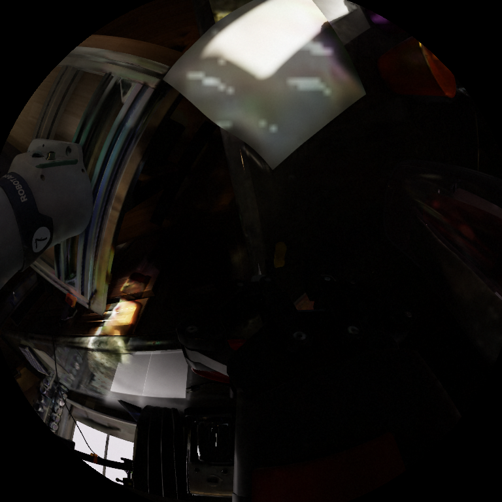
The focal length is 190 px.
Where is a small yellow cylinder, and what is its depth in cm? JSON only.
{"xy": [282, 248], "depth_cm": 19.7}
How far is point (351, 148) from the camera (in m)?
0.160
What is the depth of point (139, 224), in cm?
104.9
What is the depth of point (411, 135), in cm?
15.1
